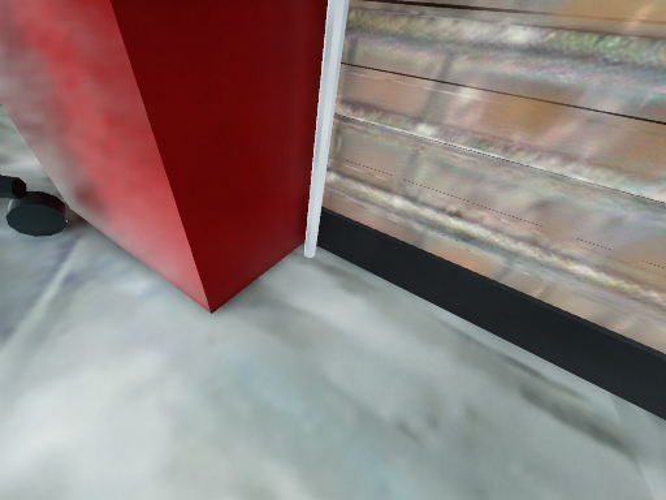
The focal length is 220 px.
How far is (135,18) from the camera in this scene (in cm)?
13.5

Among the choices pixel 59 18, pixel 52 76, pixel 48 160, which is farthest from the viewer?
pixel 48 160

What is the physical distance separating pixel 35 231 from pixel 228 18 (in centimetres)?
47.2

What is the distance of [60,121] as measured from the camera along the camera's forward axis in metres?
0.25

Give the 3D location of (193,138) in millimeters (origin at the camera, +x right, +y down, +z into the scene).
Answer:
(-122, -97, 193)

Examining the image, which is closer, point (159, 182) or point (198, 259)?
point (159, 182)

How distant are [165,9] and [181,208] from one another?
140 millimetres

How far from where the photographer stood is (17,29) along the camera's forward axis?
19.3cm

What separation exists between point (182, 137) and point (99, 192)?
0.22 metres

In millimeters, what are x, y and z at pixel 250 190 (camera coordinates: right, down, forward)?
(-104, -74, 276)

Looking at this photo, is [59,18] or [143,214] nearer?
[59,18]

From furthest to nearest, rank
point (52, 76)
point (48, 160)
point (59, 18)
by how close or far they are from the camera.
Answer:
1. point (48, 160)
2. point (52, 76)
3. point (59, 18)

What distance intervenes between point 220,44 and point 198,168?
0.10 m

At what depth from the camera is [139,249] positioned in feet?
1.09

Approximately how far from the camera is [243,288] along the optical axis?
352mm

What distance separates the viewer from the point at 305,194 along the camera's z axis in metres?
0.39

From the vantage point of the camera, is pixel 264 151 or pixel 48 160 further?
pixel 48 160

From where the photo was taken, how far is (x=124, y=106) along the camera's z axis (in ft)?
0.55

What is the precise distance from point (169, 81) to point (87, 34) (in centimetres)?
5.2

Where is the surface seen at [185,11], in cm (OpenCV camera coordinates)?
(-10.3, -16.6, 15.3)

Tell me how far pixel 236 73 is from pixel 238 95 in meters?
0.02

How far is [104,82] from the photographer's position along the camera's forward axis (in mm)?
166

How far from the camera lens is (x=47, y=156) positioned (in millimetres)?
341
